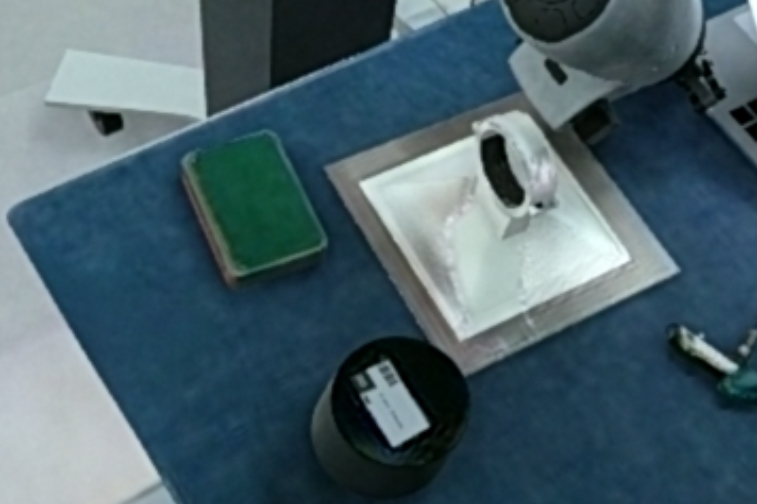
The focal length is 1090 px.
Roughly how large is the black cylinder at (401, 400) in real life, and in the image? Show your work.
True size: about 10.8 cm
Edge pixels: (346, 488), (435, 346)
Apparent size = sqrt((435 - 346)^2 + (488 - 346)^2) = 168 px
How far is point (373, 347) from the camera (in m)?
0.65
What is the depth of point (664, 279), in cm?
80.2
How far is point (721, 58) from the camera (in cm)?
91.2
